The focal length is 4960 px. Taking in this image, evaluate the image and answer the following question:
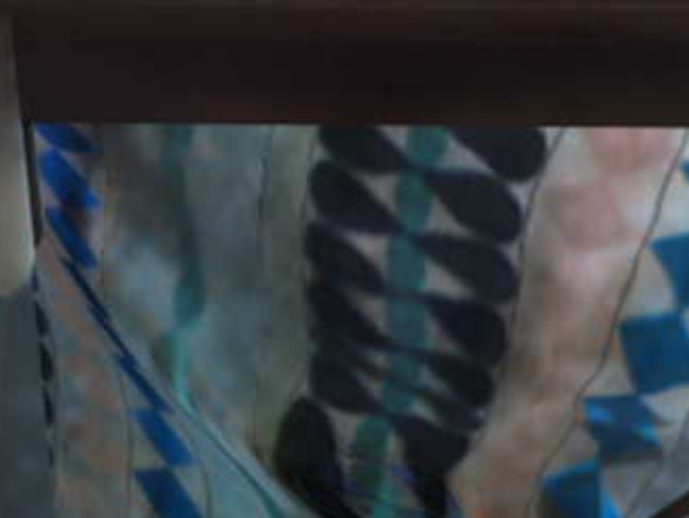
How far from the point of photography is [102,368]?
1.73m

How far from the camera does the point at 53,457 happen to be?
1.78 meters

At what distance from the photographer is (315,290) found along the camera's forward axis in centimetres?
153.5

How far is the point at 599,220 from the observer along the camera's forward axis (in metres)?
1.42

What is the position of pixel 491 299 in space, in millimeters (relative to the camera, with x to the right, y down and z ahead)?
(43, 12, 1465)

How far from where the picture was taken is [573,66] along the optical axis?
79.3cm

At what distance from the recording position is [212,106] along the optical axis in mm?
802

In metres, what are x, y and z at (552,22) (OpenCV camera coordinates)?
(0.033, -0.038, 0.788)

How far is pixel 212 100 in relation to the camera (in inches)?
31.53

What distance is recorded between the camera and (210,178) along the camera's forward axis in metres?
1.56

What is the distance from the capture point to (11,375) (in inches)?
55.56
